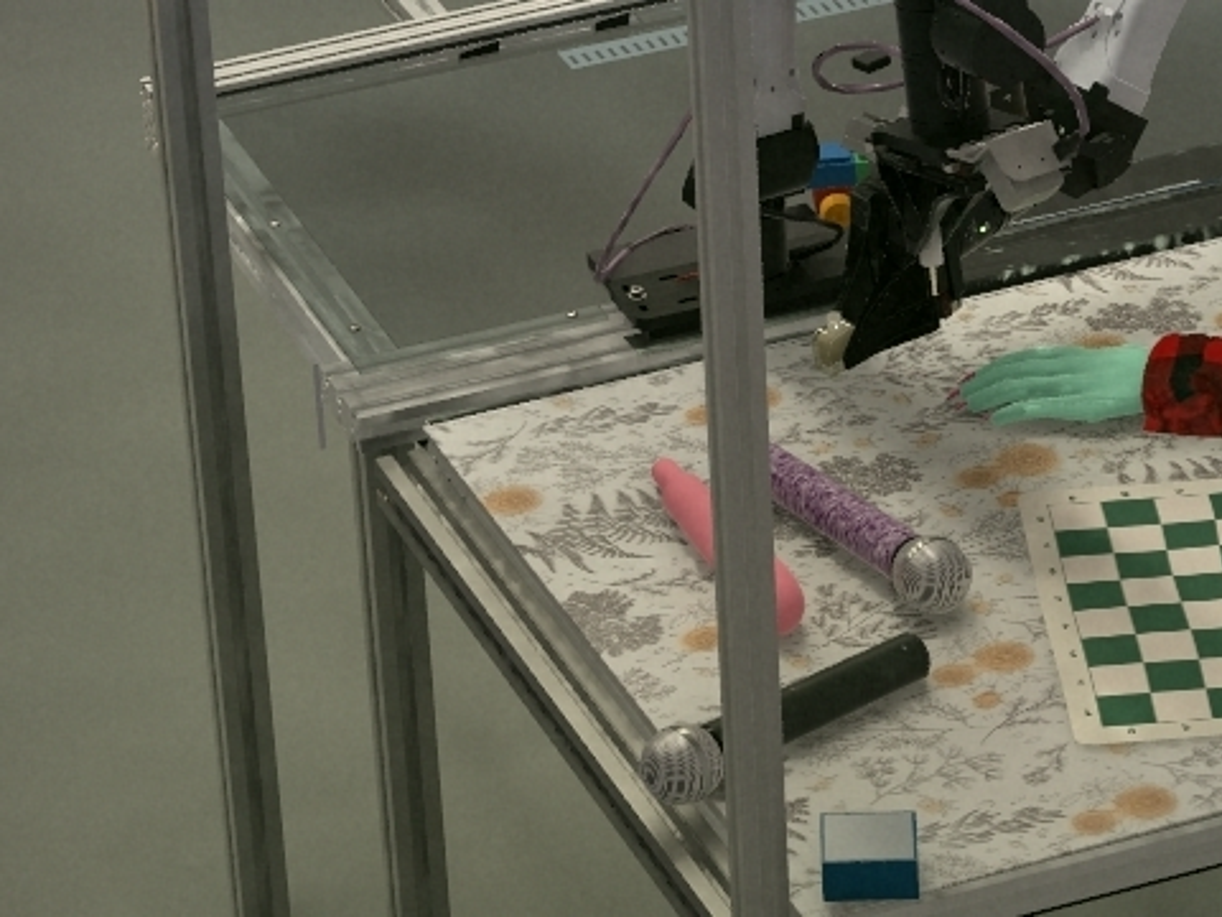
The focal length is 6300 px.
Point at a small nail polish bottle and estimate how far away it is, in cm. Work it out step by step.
Position in the image: (826, 342)
Edge pixels: (825, 374), (837, 310)
Apparent span = sqrt((837 - 825)**2 + (374 - 310)**2) = 65 px
True span ~ 4.6 cm
Distance = focal length * true span / apparent span = 6300 * 4.6 / 65 = 445.8 cm
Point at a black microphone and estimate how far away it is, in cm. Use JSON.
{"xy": [897, 668], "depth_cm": 421.1}
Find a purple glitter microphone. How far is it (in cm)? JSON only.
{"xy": [933, 569], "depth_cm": 428.6}
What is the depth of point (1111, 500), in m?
4.441
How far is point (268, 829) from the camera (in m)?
5.035
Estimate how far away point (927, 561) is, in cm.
428.7
